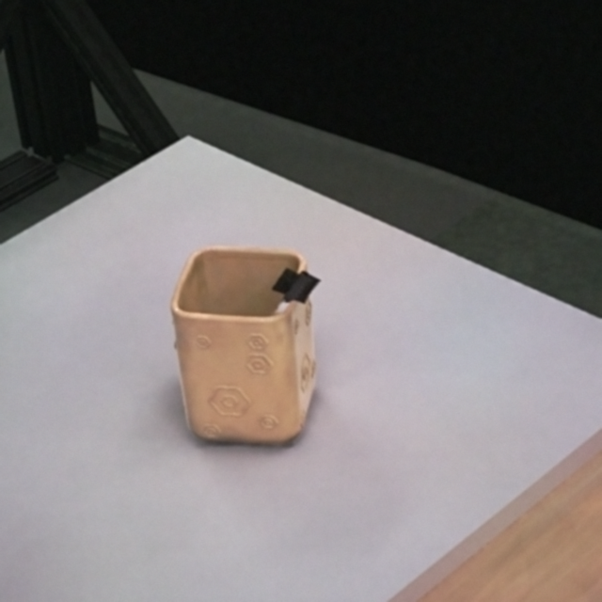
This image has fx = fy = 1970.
Calculate the distance from the tan square cup located at x=248, y=353 to the surface at x=442, y=209.
1.54m
Which is nearer to us in this shot, the tan square cup located at x=248, y=353 or the surface at x=303, y=195?
The tan square cup located at x=248, y=353
Is the camera closer to the surface at x=409, y=601 than to the surface at x=451, y=192? Return a boolean.
True
Find the distance between the surface at x=542, y=138 and the camera.
2.69m
How far away from the viewer does the surface at x=442, y=209 sit?
2.79m
Tell me the distance from the viewpoint to the surface at x=519, y=73.
2.66m
Camera distance of the surface at x=331, y=129?
2.95m
